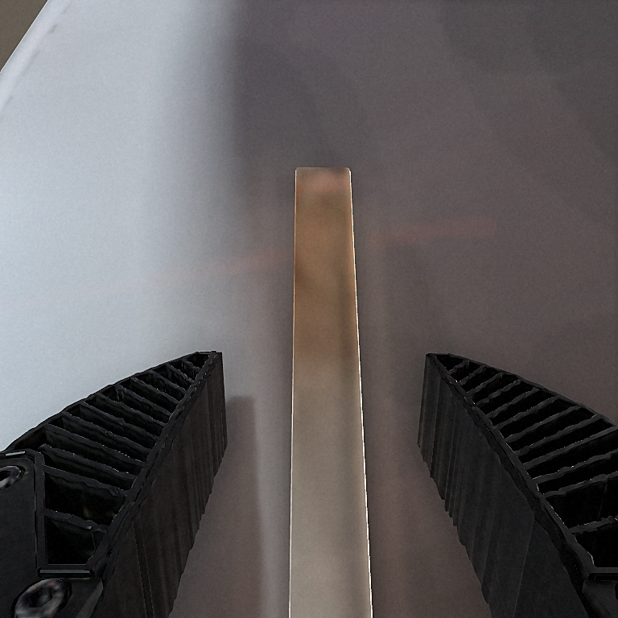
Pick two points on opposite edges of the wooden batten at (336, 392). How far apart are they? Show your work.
Real span ~ 1.7 cm
Edge pixels: (292, 392), (361, 392)
Span in the image = 361 - 292 = 69 px
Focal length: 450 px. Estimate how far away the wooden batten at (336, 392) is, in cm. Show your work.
Depth = focal length * real span / span in the image = 450 * 1.7 / 69 = 11.1 cm
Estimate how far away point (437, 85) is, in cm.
18.3
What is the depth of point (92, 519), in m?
0.06
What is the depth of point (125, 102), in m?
0.18
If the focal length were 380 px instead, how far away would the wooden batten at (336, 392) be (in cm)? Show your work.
Depth = focal length * real span / span in the image = 380 * 1.7 / 69 = 9.4 cm
